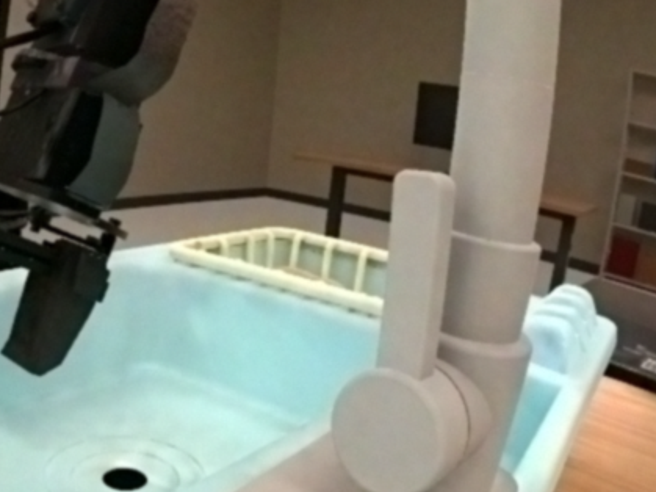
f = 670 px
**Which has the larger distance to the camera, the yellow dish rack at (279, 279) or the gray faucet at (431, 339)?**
The farther one is the yellow dish rack.

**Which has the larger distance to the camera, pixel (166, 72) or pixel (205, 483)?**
The farther one is pixel (166, 72).

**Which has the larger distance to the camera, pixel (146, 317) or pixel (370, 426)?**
The farther one is pixel (146, 317).

